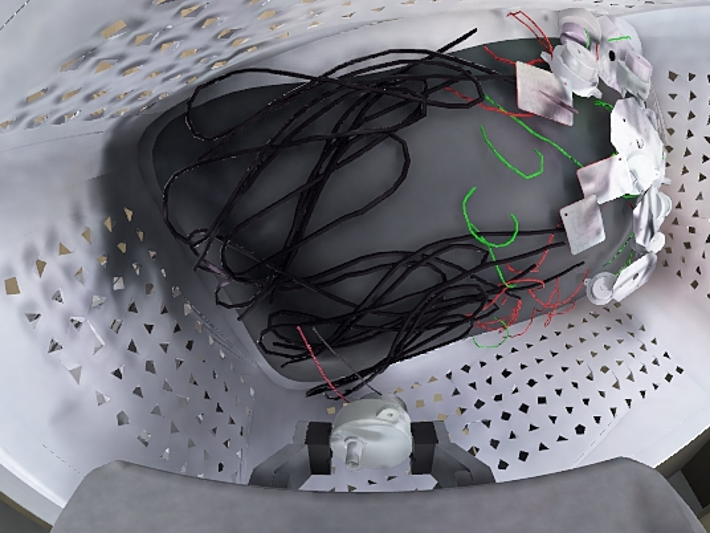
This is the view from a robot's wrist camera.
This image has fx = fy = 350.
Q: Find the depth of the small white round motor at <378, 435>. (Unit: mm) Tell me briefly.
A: Depth: 127 mm.
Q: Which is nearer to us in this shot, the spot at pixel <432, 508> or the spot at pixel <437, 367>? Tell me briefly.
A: The spot at pixel <432, 508> is closer.
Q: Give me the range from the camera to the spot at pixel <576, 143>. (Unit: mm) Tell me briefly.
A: Its depth is about 216 mm.
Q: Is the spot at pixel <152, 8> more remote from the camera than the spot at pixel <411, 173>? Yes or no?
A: no
